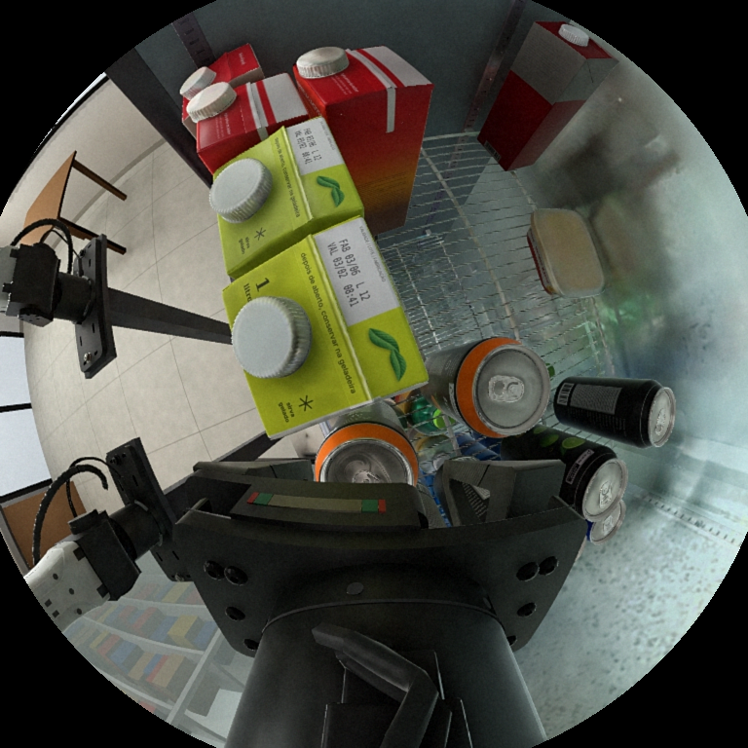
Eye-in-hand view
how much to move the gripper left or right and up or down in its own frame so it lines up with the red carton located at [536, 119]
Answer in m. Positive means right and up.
+0.185, +0.342
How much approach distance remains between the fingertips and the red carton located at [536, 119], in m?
0.076
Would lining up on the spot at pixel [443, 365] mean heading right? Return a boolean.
True
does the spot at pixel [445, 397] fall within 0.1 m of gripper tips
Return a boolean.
True
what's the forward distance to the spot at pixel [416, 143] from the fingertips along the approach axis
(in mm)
32
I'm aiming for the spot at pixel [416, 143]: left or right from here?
right
